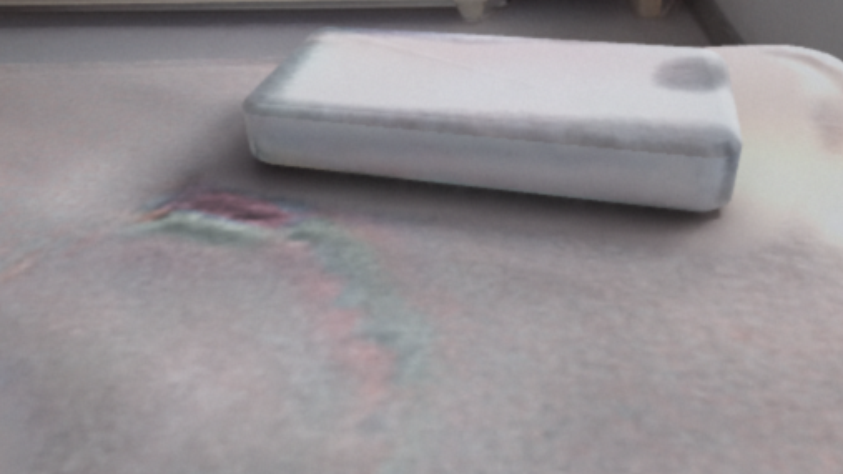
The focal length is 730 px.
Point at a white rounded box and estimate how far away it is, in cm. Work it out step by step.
Location: (609, 103)
Endpoints: (262, 81), (741, 134)
Size in the image = sqrt((741 - 262)^2 + (134 - 81)^2) = 482 px
Actual size ≈ 14.3 cm
Distance from the camera = focal length * actual size / size in the image = 730 * 14.3 / 482 = 21.7 cm
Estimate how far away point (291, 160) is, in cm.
22.7
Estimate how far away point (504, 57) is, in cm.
24.3
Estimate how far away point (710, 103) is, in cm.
20.9
